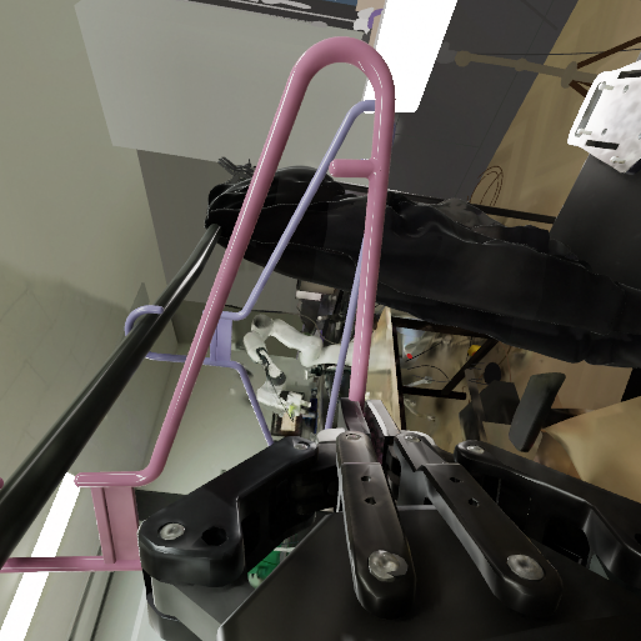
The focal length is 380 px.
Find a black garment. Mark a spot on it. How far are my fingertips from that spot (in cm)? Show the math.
Where the fingertips would meet: at (359, 422), depth: about 17.2 cm
Black garment: at (449, 285), depth: about 62.8 cm
Forward = object depth - fingertip depth = 62.8 - 17.2 = 45.6 cm
Right of the fingertips: about 23.0 cm
Down from the fingertips: about -16.2 cm
Total distance = sqrt(forward^2 + right^2 + down^2) = sqrt(45.6^2 + 23.0^2 + (-16.2)^2) = 53.6 cm
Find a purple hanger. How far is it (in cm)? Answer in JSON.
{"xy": [221, 359], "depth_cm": 35.6}
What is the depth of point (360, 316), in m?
0.152
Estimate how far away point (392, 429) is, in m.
0.140
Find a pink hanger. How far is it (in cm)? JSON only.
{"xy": [113, 529], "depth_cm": 18.2}
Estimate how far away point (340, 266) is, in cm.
67.4
